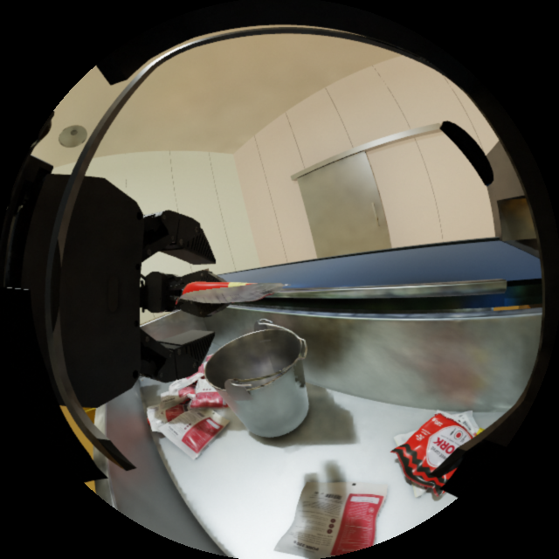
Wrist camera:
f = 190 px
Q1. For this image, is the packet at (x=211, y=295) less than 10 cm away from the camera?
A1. No

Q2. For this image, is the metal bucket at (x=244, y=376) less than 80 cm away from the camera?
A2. Yes

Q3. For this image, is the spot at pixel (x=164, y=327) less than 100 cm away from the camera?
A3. Yes

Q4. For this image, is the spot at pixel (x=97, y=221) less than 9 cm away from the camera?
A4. Yes

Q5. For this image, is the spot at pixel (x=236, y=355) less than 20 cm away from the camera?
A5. No

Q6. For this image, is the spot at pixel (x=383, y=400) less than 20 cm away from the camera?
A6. No

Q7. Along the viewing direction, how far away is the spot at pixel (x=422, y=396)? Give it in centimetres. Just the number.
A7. 27.8

